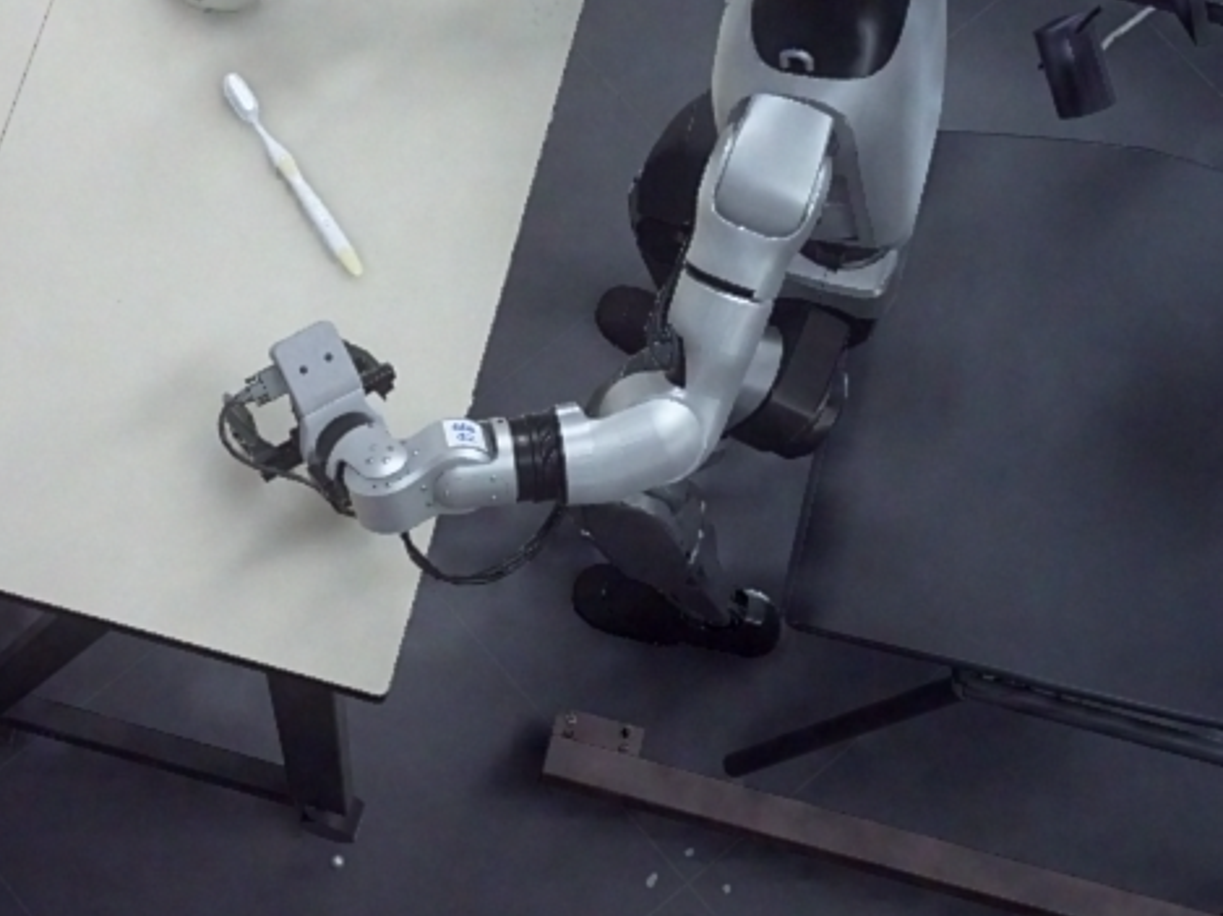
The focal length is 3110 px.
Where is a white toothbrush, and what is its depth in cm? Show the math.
Pixel: (235, 92)
Opposite edges: (226, 76), (359, 275)
Span in the image = √((359 − 226)² + (275 − 76)²) = 239 px
Physical span ≈ 18.9 cm
Distance from the camera = focal length × physical span ÷ span in the image = 3110 × 18.9 ÷ 239 = 245.9 cm
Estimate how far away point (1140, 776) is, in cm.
301.0
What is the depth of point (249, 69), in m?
2.40
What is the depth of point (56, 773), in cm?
297.8
